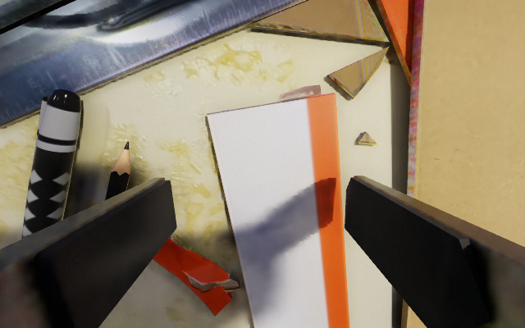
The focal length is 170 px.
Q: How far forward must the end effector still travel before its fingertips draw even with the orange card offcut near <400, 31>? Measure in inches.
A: 0.4 in
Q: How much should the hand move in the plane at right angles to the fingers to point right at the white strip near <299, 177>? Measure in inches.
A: Right: 0.8 in and up: 0.3 in
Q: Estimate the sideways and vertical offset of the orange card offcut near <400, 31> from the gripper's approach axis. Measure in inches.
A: Right: 2.3 in and up: 2.8 in
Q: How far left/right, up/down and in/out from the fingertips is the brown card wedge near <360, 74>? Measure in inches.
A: Right: 1.7 in, up: 2.2 in and forward: 0.5 in
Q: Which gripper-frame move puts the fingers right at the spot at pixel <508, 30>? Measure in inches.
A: Right: 3.8 in, up: 2.7 in and forward: 0.2 in
